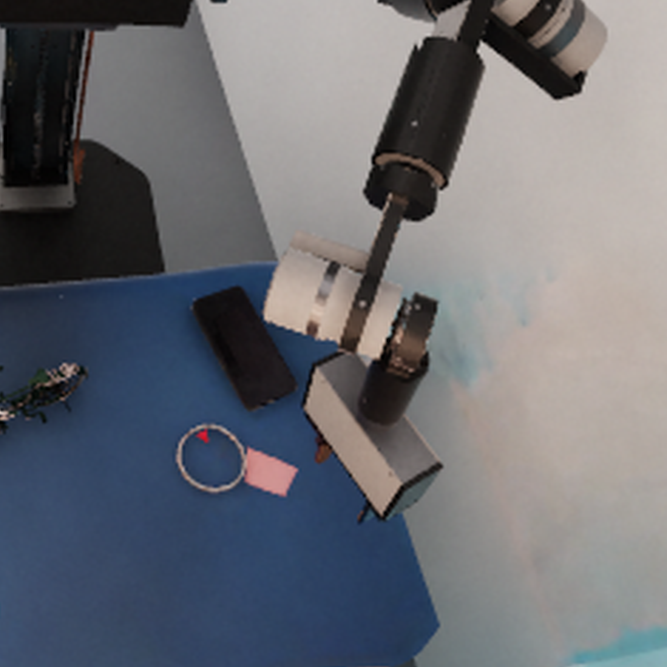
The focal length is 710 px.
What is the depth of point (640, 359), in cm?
92.5
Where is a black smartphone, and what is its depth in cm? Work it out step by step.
Pixel: (256, 390)
Edges: (214, 292), (272, 399)
Size in pixels = sqrt((272 - 214)^2 + (399 - 292)^2) = 122 px
Real size ≈ 16.4 cm
Depth = focal length * real size / size in pixels = 710 * 16.4 / 122 = 95.4 cm
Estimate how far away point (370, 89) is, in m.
1.465
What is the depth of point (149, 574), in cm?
73.6
